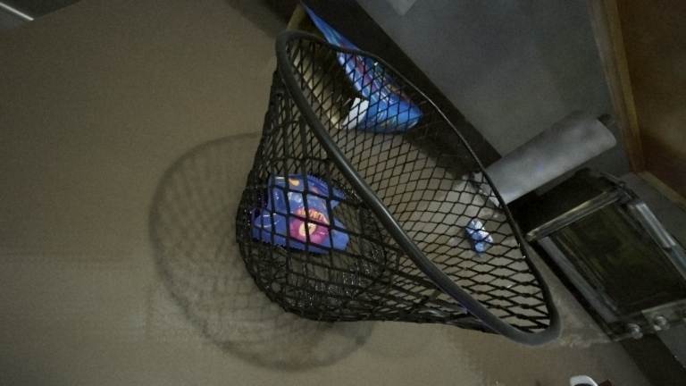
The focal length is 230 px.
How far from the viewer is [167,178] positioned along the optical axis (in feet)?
0.448

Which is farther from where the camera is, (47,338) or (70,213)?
(70,213)

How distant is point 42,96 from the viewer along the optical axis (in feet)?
0.390

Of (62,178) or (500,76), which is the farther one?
(500,76)

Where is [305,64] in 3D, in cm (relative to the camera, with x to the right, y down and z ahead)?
(-6.0, -20.2, 37.0)

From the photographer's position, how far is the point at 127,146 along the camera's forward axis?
0.132 m

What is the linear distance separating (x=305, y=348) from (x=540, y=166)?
2.548 ft

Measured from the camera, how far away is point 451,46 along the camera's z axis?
0.557 meters

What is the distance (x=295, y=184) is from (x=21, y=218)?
0.122 metres

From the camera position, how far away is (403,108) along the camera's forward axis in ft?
1.409

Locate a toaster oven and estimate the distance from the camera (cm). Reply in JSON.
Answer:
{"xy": [587, 255], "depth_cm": 72.3}

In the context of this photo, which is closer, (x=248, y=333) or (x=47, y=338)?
(x=47, y=338)

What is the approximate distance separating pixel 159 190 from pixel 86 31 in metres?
0.130

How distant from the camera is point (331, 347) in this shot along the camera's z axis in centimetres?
14.3

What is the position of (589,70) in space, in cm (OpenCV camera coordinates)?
(67.1, -33.5, 64.0)

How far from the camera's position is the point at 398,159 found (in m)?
0.424

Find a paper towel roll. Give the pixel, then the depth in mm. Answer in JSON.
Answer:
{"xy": [508, 172], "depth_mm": 687}

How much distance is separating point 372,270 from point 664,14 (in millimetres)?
724

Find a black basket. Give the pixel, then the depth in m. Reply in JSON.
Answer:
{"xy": [445, 284], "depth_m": 0.051}

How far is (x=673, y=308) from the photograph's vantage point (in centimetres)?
69.5
